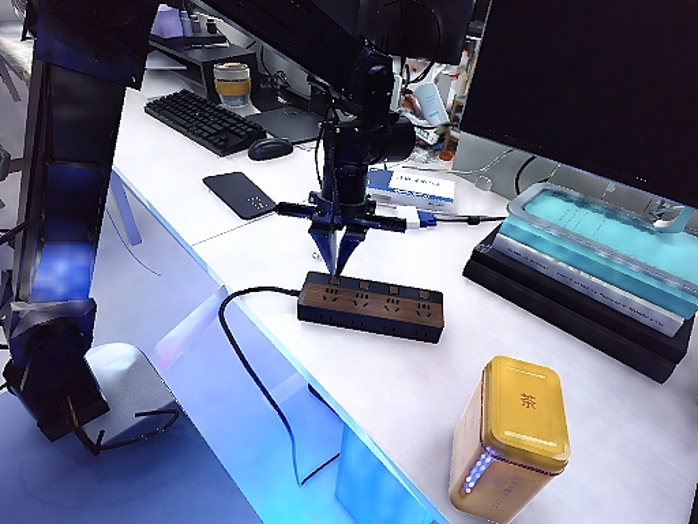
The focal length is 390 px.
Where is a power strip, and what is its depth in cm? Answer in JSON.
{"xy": [389, 311], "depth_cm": 50.7}
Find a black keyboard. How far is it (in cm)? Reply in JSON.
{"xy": [184, 105], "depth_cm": 101.9}
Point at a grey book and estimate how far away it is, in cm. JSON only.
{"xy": [650, 315], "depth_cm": 49.0}
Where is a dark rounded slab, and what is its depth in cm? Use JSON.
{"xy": [246, 208], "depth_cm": 71.3}
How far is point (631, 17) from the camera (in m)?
0.434
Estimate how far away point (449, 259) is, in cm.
65.0
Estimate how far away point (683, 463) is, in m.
0.412
